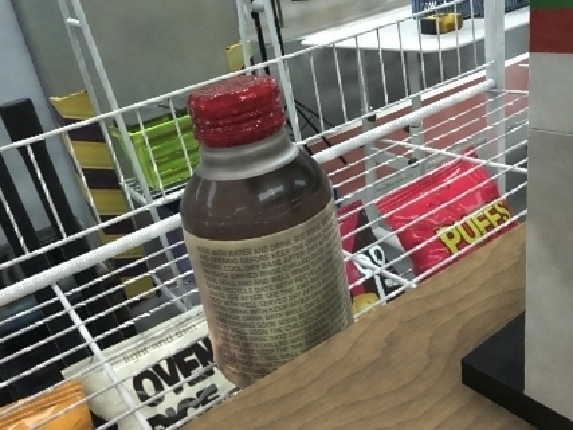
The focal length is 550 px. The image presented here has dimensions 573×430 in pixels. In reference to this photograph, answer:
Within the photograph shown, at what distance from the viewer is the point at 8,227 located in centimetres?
99.5

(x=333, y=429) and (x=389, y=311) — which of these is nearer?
(x=333, y=429)

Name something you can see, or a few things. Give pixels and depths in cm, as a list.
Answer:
- bottle (295, 300): 21.8 cm
- white wire rack (498, 132): 63.1 cm

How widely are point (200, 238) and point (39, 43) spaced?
1.602 m

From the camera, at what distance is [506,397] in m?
0.128

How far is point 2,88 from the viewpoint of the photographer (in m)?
1.659

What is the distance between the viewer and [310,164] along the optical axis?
22.2 cm

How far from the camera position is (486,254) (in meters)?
0.191

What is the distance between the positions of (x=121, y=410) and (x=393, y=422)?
1.127ft

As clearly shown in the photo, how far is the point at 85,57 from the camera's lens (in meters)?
1.667

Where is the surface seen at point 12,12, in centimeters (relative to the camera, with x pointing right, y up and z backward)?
(-82.3, 60.7, -161.9)

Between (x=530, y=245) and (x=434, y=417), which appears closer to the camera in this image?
(x=530, y=245)

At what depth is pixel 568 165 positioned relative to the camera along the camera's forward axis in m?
0.094

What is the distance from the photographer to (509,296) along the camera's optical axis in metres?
0.168

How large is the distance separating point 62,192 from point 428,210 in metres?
0.997

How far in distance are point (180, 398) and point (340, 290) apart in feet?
0.820

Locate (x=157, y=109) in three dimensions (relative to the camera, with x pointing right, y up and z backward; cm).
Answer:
(-39.8, 32.6, -168.0)

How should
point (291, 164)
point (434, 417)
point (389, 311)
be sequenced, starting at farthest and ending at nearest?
point (291, 164) > point (389, 311) > point (434, 417)
